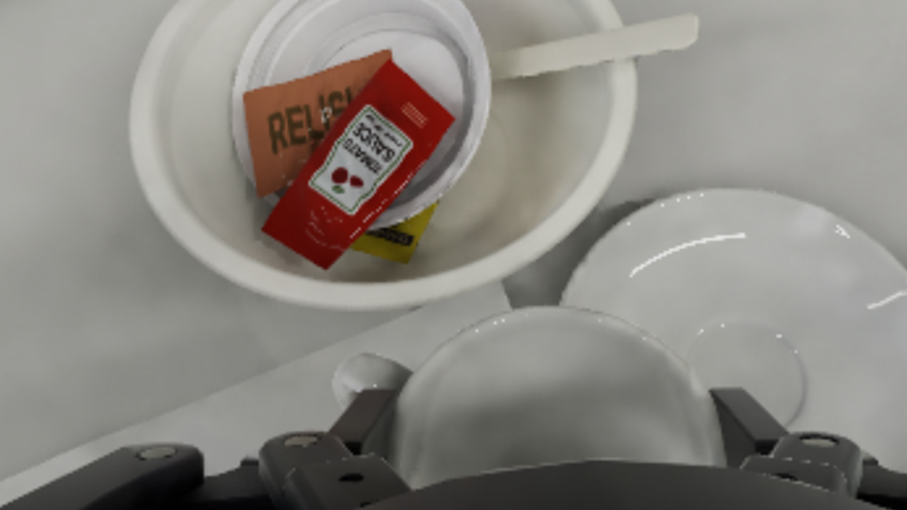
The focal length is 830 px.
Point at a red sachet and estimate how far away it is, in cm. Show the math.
Location: (395, 124)
Edges: (293, 250), (422, 89)
Apparent size = √((422 − 293)² + (250 − 89)²) = 206 px
Actual size ≈ 6.6 cm
Distance from the camera = focal length × actual size / apparent size = 830 × 6.6 / 206 = 26.6 cm
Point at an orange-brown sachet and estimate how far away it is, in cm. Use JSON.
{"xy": [288, 108], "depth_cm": 27.8}
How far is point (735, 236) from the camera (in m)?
0.275
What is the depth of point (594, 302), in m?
0.260
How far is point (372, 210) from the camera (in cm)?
25.6
